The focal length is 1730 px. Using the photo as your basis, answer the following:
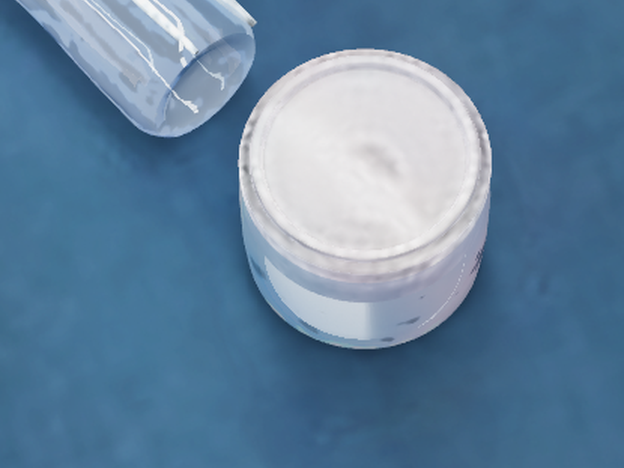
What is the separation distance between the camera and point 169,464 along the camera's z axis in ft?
1.702

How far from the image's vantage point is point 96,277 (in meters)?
0.544

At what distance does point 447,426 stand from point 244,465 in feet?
0.203

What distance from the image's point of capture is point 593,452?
1.698 feet

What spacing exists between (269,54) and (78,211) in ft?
0.273

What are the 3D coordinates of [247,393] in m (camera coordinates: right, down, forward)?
(-0.020, 0.049, 0.527)

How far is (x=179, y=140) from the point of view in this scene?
0.563 metres

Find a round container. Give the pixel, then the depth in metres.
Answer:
(283,291), 0.506 metres

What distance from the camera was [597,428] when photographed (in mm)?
520

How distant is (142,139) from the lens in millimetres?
563

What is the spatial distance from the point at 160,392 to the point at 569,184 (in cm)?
14.5

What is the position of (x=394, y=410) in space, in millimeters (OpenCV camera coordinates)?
(25, 53, 524)

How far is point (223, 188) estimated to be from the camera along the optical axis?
555 millimetres

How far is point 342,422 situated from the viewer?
52.3 centimetres
